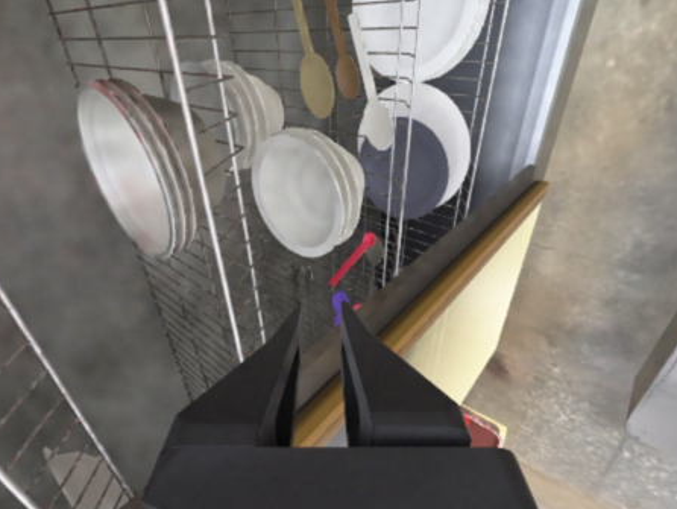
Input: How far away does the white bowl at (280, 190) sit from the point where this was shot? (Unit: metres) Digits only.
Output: 0.574
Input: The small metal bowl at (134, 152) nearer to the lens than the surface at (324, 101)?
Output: Yes.
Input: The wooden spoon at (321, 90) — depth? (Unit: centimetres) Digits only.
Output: 54.3
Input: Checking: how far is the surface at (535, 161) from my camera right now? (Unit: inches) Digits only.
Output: 34.7
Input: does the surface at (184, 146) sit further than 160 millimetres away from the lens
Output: Yes.
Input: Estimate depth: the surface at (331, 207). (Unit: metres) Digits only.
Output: 0.552
